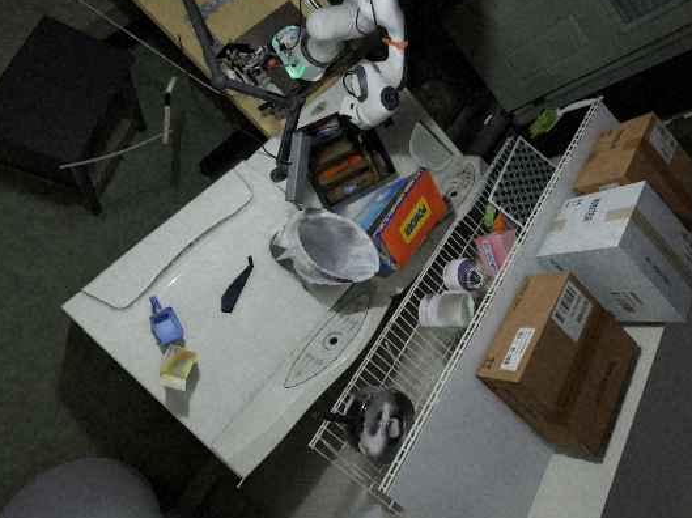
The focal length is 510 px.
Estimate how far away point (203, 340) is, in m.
1.488
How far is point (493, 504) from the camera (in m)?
1.070
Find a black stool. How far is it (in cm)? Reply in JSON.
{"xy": [34, 90], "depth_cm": 161.2}
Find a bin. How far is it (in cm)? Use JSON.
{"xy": [334, 246], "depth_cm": 164.9}
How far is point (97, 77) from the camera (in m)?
1.709
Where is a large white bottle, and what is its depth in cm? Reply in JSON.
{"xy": [440, 313], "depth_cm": 141.5}
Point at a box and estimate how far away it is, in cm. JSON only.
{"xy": [650, 272], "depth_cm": 110.6}
